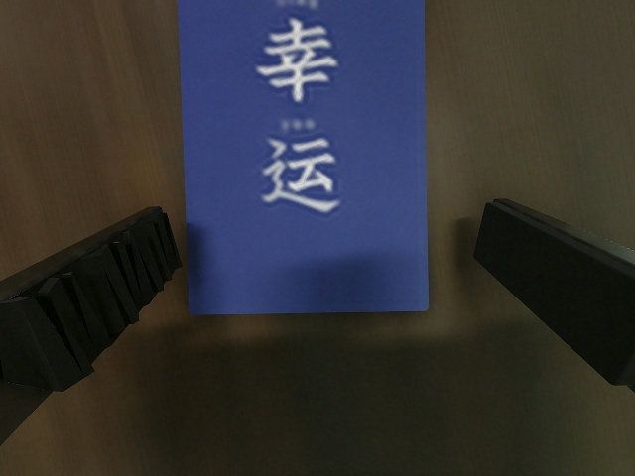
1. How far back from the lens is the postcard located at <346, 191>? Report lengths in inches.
4.1in
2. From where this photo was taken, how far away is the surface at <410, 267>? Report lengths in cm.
10.4cm
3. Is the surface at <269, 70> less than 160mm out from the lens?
Yes
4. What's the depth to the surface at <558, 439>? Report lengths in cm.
10.9cm
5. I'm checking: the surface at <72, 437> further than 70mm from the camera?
Yes
